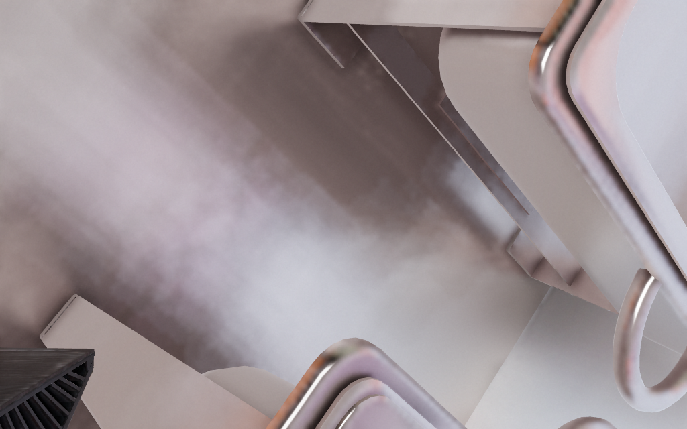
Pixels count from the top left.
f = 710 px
The depth of the spot at pixel (673,127) is 39.8cm.
The photo places the spot at pixel (15,315) at a depth of 33.3cm.
The camera's distance to the spot at pixel (449,299) comes out to 51.5cm.
In the depth comparison of the spot at pixel (492,18) and the spot at pixel (421,114), the closer one is the spot at pixel (492,18).
The camera sees the spot at pixel (238,389) at a depth of 24.5cm.
The camera sees the spot at pixel (1,300) at a depth of 32.8cm.
The distance separating the spot at pixel (421,114) and the spot at pixel (238,389) is roughly 26.5cm.
